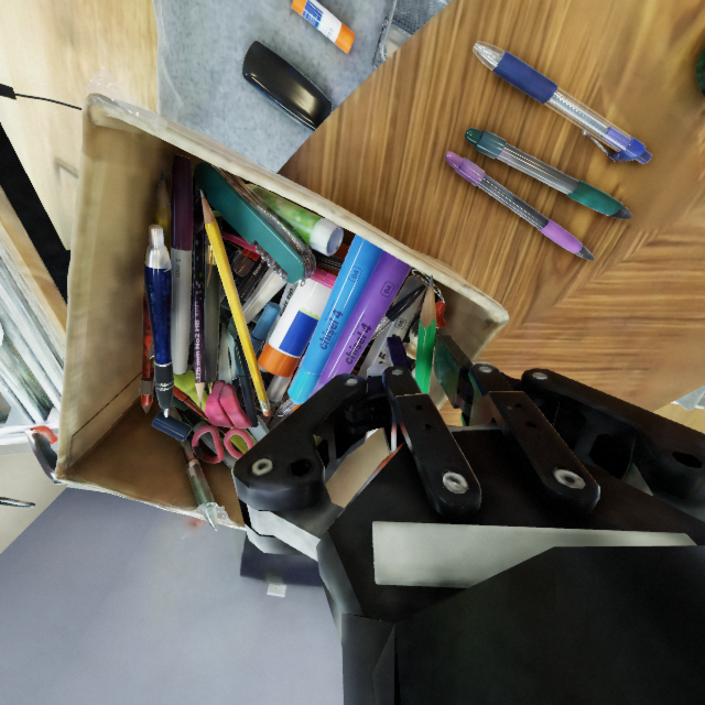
<question>Across and up/down, how far is the clear blue pen @ column 614, row 134 from where the TCP is pointing, in cm?</question>
<answer>Right: 13.3 cm; up: 11.3 cm</answer>
<question>Gripper needs to face the blue marker @ column 348, row 284. What's the shift across and up/down, in cm?</question>
<answer>Left: 3.7 cm; up: 3.1 cm</answer>
<question>Can you tell me the distance from the gripper's fingers to the teal pocket knife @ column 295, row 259, in cm?</question>
<answer>Approximately 8.5 cm</answer>
<question>In the image from the wrist camera, what shift lines the gripper up on the ballpoint @ column 155, row 278, in cm?</question>
<answer>Left: 14.7 cm; up: 3.4 cm</answer>
<question>Need the left-right offset of pixel column 331, row 483 wrt the fingertips. I need it in cm.</question>
<answer>Left: 5.4 cm</answer>
<question>How far in the gripper's pointing direction does the blue marker @ column 348, row 284 lie beyond the fingertips, in cm?</question>
<answer>Approximately 2.7 cm</answer>
<question>L/R offset to pixel column 362, row 373 from the tips, in cm?</question>
<answer>Left: 2.7 cm</answer>
